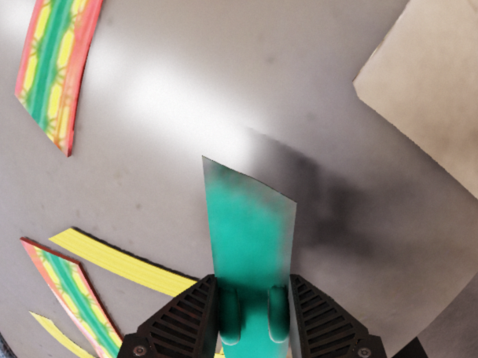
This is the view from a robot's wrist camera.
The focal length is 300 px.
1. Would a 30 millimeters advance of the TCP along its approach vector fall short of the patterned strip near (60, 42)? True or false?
True
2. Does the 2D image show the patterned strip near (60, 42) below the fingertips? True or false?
False
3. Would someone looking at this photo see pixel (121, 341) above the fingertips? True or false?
False
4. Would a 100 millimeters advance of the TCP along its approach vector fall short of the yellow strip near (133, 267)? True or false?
False
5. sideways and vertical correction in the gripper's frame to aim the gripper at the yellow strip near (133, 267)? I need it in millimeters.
84 millimeters left, 25 millimeters down
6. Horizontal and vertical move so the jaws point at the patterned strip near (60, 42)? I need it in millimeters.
115 millimeters left, 124 millimeters up
